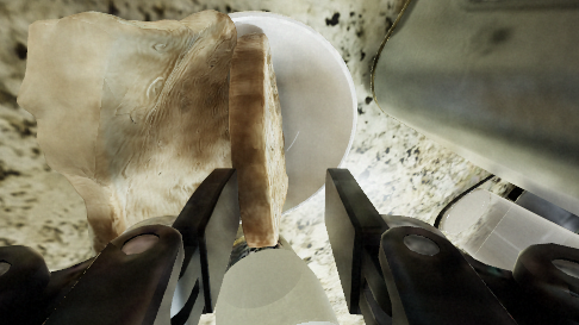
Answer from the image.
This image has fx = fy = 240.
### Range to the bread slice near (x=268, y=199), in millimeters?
Around 85 millimeters.

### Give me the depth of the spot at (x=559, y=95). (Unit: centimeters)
Around 8.7 centimeters.

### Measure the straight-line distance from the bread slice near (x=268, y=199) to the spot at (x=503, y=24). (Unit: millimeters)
Around 125 millimeters.

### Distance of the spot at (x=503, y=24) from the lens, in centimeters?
Around 10.6 centimeters.

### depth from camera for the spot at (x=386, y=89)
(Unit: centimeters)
Around 16.4 centimeters.

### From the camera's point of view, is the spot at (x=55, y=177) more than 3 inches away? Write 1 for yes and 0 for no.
1

